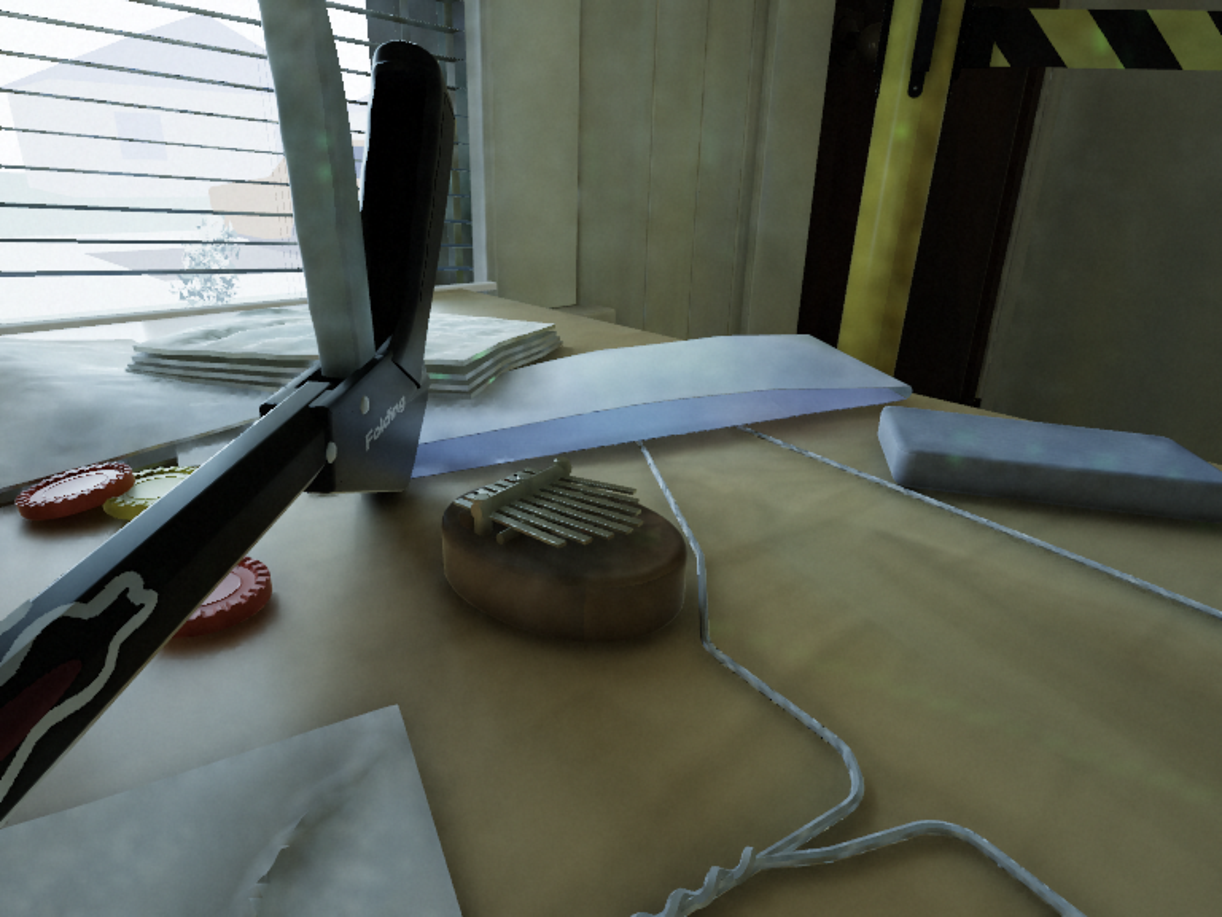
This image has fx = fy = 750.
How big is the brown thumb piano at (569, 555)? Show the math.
Physical size ≈ 6.6 cm
Edges: (452, 502), (682, 606)
Size in the image = √((682 − 452)² + (606 − 502)²) = 252 px
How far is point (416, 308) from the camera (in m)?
0.249
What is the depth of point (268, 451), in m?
0.162
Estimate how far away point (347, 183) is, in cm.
19.3
